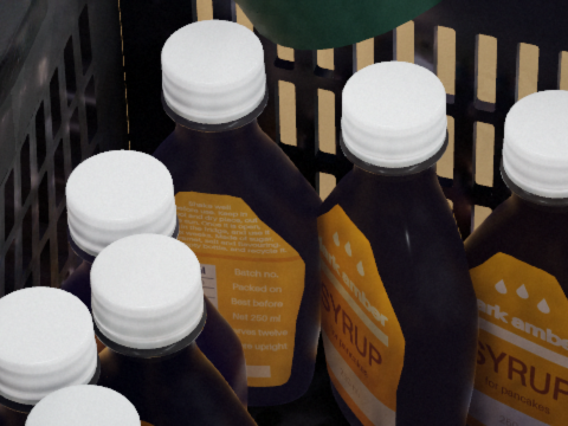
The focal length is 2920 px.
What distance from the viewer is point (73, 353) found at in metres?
0.937

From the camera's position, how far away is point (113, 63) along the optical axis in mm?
1096

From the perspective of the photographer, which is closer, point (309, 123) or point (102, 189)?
point (102, 189)

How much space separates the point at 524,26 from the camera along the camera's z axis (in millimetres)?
1025

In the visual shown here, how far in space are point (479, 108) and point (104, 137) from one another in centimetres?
14.7

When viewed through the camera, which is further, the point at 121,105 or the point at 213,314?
the point at 121,105

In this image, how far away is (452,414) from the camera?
3.585 ft

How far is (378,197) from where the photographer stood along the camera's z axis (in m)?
1.039

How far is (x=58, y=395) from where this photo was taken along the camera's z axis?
0.923 m

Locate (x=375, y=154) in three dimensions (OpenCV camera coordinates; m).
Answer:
(0.032, -0.020, 1.019)

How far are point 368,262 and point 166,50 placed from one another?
0.105 meters

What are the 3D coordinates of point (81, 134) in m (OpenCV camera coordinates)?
(-0.075, -0.029, 1.076)

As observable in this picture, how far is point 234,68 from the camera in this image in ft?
3.396

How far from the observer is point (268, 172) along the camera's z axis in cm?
106.8

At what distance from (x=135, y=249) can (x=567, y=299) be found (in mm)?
164

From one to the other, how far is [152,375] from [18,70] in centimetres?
11.2
